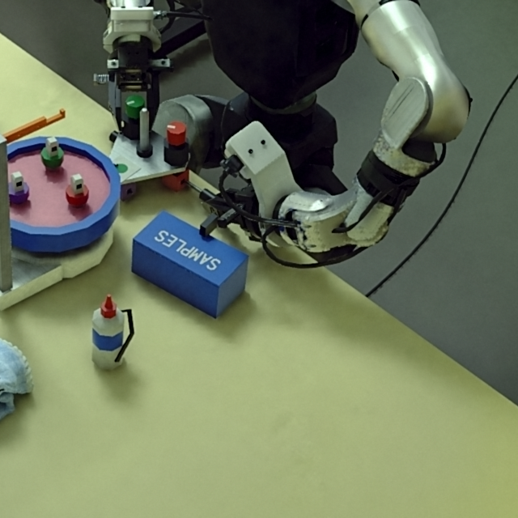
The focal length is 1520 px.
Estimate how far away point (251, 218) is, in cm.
164.2
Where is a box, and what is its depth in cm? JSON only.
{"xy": [215, 274], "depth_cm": 163.7}
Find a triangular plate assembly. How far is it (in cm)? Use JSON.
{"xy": [137, 146], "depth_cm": 178.8}
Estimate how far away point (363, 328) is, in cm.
165.9
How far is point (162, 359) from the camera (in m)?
1.622
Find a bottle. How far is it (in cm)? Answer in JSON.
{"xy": [108, 341], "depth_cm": 157.8}
